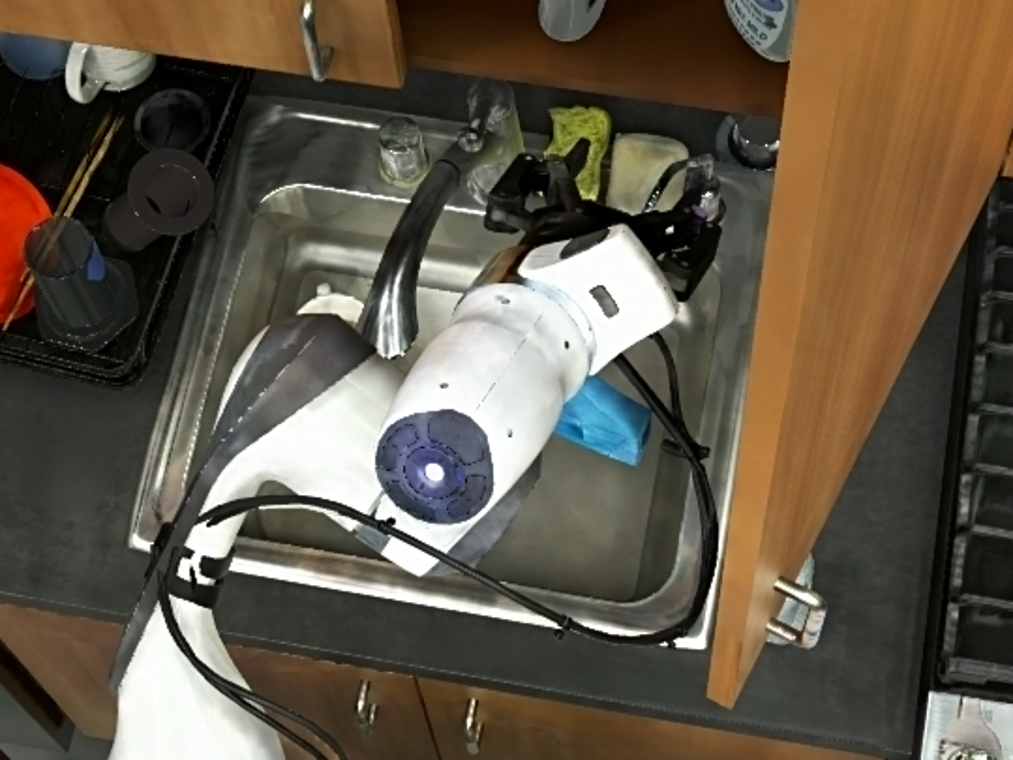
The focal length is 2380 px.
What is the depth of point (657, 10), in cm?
183.8
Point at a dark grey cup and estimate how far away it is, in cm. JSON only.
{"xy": [87, 280], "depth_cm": 216.8}
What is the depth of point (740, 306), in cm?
228.9
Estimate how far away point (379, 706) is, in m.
2.438
